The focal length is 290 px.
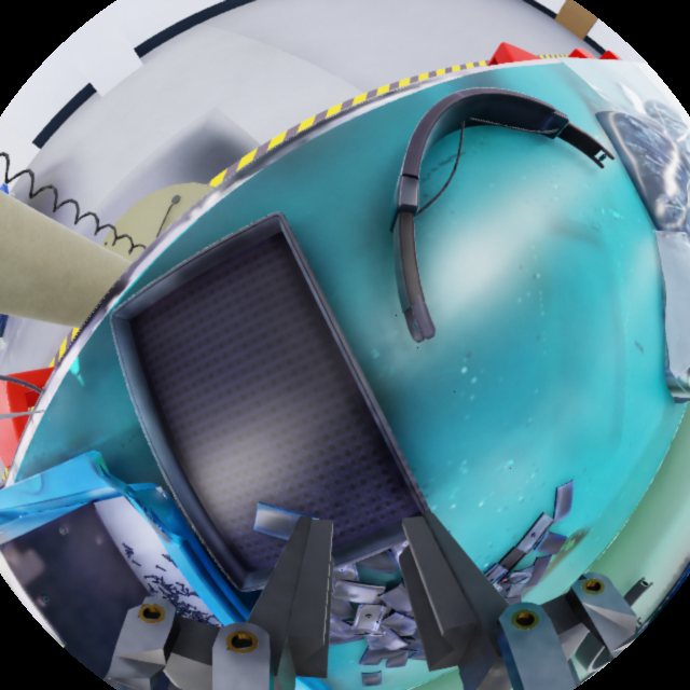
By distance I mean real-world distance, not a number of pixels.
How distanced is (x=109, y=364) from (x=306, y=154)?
172 mm

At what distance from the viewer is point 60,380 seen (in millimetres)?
130

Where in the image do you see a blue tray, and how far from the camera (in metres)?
(136, 520), 0.114 metres

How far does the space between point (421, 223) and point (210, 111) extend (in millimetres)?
1627

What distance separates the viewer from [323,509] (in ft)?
0.358

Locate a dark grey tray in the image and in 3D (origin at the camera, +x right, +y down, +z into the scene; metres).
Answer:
(208, 385), at (-0.059, 0.018, 0.114)

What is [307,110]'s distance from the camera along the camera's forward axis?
1.011 metres

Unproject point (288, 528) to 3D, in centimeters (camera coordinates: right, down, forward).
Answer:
(-2.5, 8.0, 10.5)

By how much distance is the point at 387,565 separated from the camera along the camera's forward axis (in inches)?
4.71

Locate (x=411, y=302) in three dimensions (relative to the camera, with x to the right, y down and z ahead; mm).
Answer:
(26, -17, 108)

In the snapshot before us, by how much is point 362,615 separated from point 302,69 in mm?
1942

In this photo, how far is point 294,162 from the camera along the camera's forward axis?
0.140m

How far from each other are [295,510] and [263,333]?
78 mm

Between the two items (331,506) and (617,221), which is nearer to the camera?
(331,506)

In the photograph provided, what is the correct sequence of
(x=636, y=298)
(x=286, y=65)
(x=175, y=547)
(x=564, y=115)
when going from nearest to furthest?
(x=175, y=547)
(x=564, y=115)
(x=636, y=298)
(x=286, y=65)

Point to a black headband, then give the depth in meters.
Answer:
[552, 124], 0.127 meters

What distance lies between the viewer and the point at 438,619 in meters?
0.040

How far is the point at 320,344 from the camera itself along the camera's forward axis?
0.116 metres

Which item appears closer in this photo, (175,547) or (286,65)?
(175,547)

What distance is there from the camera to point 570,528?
12.3 centimetres

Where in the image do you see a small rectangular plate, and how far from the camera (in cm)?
(564, 500), 12.2 cm
